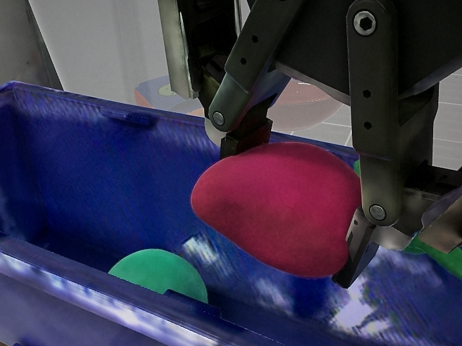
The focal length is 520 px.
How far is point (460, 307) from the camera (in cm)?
28.3
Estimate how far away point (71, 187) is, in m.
0.398
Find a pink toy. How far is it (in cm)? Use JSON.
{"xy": [285, 224], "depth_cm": 17.3}
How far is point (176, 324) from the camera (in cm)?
18.3
